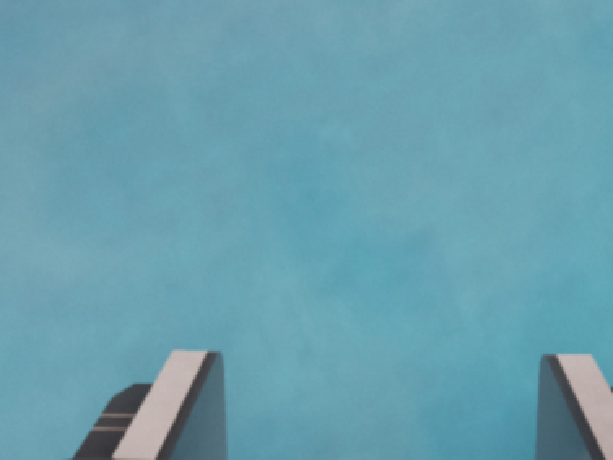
Pixel x=91, y=273 appears at a camera distance of 21.4 cm.
In camera coordinates, pixel x=306, y=197 has a depth of 21.2 cm.
The estimated distance from pixel x=387, y=132 to pixel x=208, y=293 is 4.8 cm.
From pixel x=91, y=273 to pixel x=306, y=197 it is 4.5 cm.
Pixel x=208, y=293 appears at a camera distance of 21.2 cm.
Pixel x=480, y=112 lies at a distance from pixel x=17, y=176 of about 9.4 cm.
